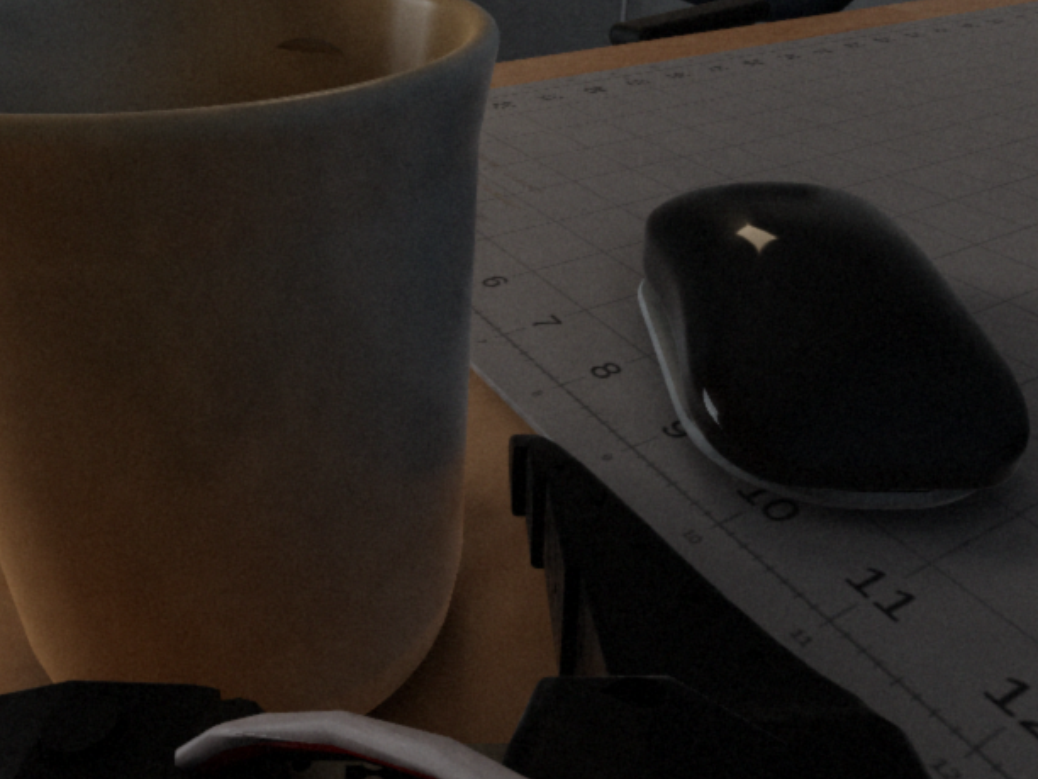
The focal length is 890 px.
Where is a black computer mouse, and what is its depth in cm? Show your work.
Pixel: (811, 372)
Edge pixels: (672, 397), (961, 298)
Apparent size = √((961 - 672)² + (397 - 298)²) = 305 px
True size ≈ 6.2 cm
Distance = focal length · true size / apparent size = 890 · 6.2 / 305 = 18.1 cm
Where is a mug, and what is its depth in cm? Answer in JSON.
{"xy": [180, 179], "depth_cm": 7.9}
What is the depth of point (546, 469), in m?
0.12
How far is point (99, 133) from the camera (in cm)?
7.6
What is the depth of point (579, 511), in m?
0.11
